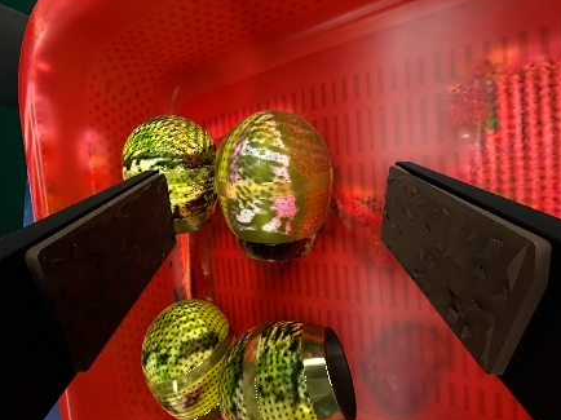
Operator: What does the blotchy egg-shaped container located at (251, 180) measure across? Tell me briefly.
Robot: About 4.9 cm.
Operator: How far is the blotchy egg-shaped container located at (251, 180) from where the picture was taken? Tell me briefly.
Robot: Its depth is about 9.6 cm.
